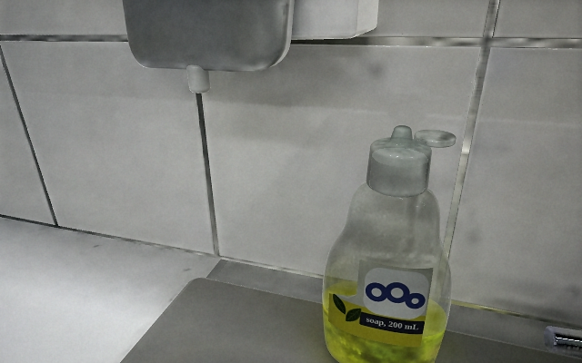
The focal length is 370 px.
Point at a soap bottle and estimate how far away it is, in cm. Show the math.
Position in the image: (364, 272)
Endpoints: (323, 272), (450, 272)
Size in pixels = 450 - 323 = 127 px
Actual size ≈ 7.2 cm
Distance = focal length × actual size / size in pixels = 370 × 7.2 / 127 = 21.0 cm
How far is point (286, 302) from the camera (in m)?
0.30
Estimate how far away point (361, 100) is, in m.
0.26
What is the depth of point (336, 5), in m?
0.16
